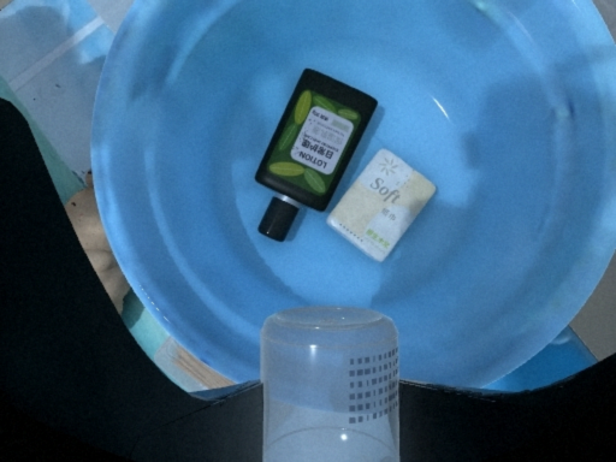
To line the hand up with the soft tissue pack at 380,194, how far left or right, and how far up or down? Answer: Right by 4.3 centimetres, then up by 2.1 centimetres.
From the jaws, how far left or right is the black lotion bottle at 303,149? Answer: Left by 0.9 centimetres.
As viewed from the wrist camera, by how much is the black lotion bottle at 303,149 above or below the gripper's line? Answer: Up by 4.9 centimetres.
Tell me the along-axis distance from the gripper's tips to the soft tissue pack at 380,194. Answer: ~14.3 centimetres.
